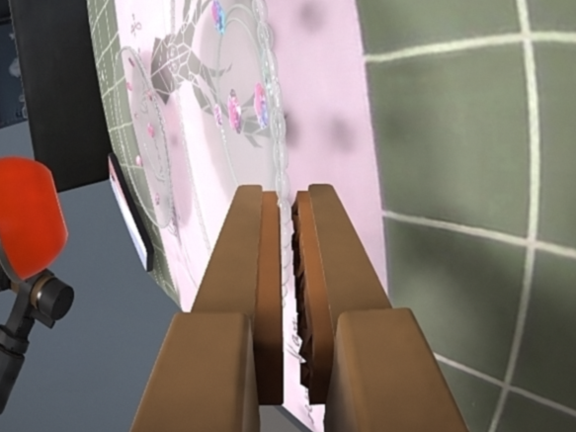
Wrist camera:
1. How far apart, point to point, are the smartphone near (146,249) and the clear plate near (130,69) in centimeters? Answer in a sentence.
A string stretched from the smartphone near (146,249) to the clear plate near (130,69) would measure 21.6 centimeters.
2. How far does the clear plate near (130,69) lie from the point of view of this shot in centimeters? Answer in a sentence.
From the viewpoint of this photo, the clear plate near (130,69) is 25.7 centimeters away.
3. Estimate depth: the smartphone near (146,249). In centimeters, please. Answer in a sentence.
Seen from the camera, the smartphone near (146,249) lies at a depth of 40.4 centimeters.
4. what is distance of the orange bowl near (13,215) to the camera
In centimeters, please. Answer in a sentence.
In this image, the depth of the orange bowl near (13,215) is roughly 24.8 centimeters.
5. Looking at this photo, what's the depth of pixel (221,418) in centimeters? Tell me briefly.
The depth of pixel (221,418) is 2.3 centimeters.
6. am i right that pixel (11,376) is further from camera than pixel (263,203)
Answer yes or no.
Yes
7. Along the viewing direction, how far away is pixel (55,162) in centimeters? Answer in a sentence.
From the viewpoint of this photo, pixel (55,162) is 53.8 centimeters away.
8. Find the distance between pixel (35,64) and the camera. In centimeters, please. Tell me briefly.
Pixel (35,64) is at a depth of 49.1 centimeters.
